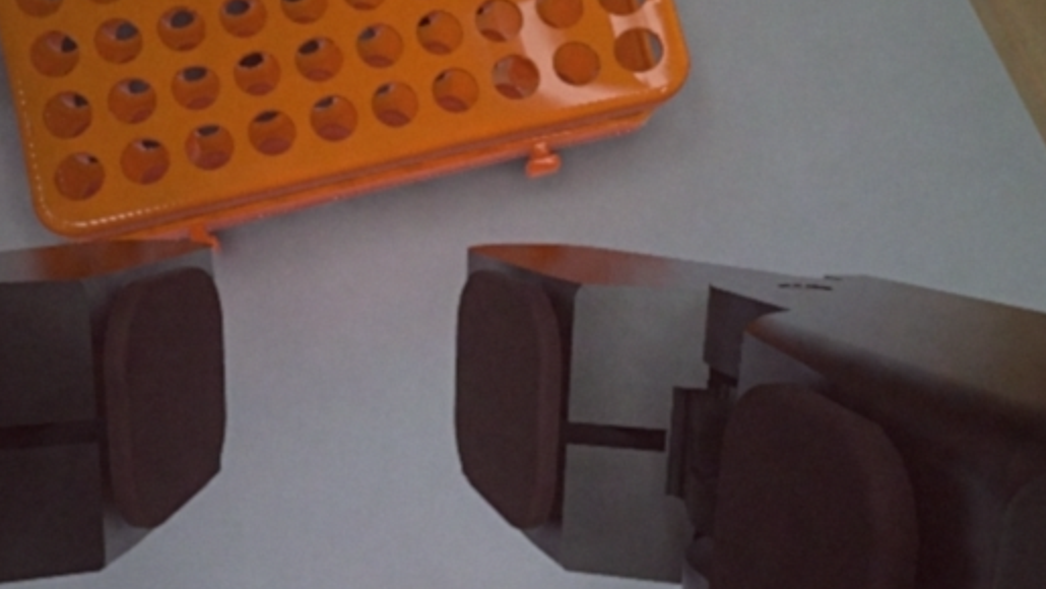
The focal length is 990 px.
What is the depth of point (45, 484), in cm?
10.6
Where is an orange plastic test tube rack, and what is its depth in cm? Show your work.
Location: (541, 33)
Opposite edges: (10, 85), (684, 85)
Size in pixels = 684 - 10 = 674 px
Actual size ≈ 23.6 cm
Distance from the camera = focal length × actual size / size in pixels = 990 × 23.6 / 674 = 34.7 cm
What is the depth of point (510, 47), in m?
0.351
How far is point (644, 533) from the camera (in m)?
0.109
